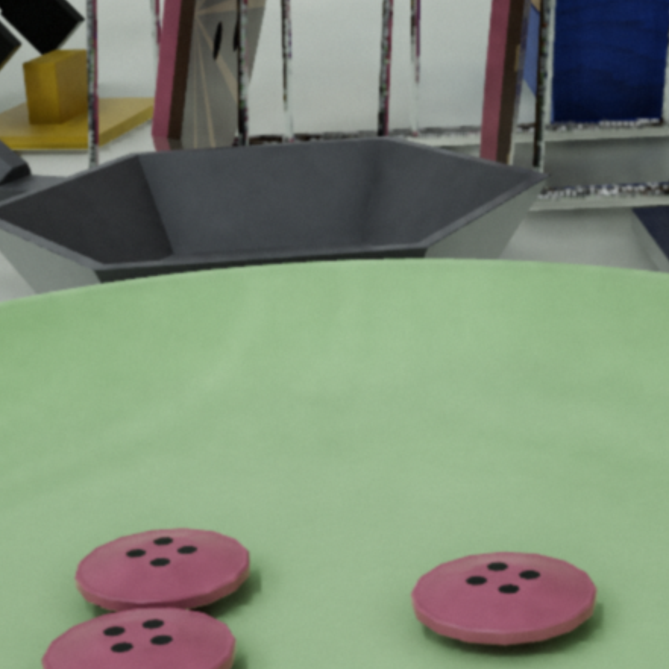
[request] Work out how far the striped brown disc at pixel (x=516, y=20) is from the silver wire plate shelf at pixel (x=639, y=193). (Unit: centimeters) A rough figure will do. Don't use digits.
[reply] Six centimetres.
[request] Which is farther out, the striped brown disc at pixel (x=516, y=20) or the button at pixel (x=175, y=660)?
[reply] The striped brown disc.
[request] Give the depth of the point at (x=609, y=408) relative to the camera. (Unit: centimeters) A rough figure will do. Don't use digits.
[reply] Twenty-nine centimetres.
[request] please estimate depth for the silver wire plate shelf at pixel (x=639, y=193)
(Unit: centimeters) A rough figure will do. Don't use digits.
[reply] Forty-five centimetres.
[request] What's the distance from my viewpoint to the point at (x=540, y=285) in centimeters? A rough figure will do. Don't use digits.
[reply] Thirty-one centimetres.
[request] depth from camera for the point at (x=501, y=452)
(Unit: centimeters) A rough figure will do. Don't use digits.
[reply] Twenty-nine centimetres.
